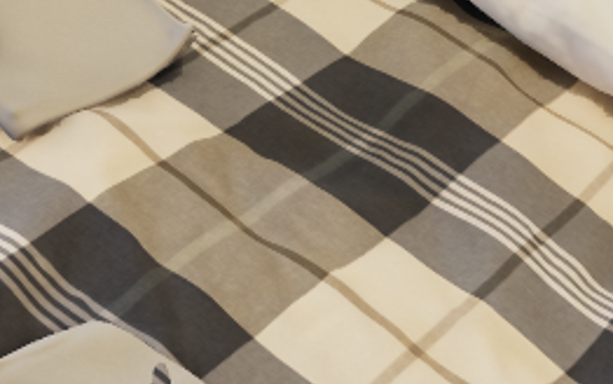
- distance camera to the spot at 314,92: 123 cm
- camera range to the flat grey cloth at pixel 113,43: 118 cm
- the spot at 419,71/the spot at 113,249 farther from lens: the spot at 419,71
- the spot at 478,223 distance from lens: 113 cm
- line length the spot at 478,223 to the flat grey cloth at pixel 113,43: 31 cm
